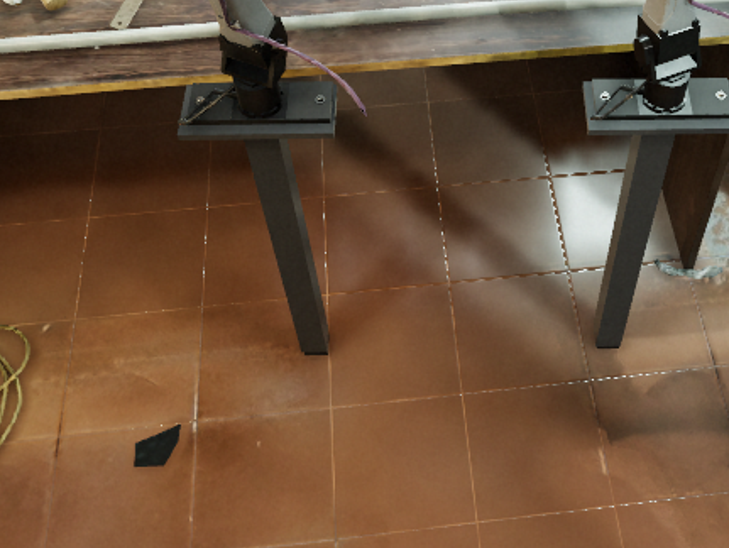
Say the depth of point [555, 465].
~1.99 m

Give me the depth of point [227, 374].
~2.16 m

The long white plastic pipe located at [17, 44]: less than 1 m from camera? True or false?
False

distance from camera to point [213, 224]?
~2.36 m

From where this photo was taken, how far away is point [594, 217]?
~2.29 m

